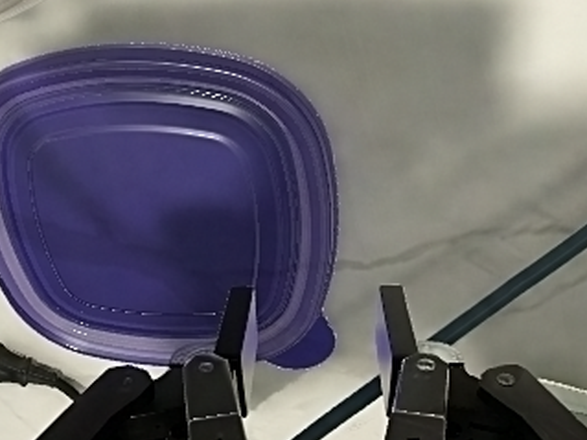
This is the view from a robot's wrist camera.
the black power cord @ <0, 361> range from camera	31 centimeters.
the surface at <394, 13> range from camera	21 centimeters.
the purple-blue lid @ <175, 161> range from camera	24 centimeters.
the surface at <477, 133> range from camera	23 centimeters.
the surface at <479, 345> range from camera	30 centimeters.
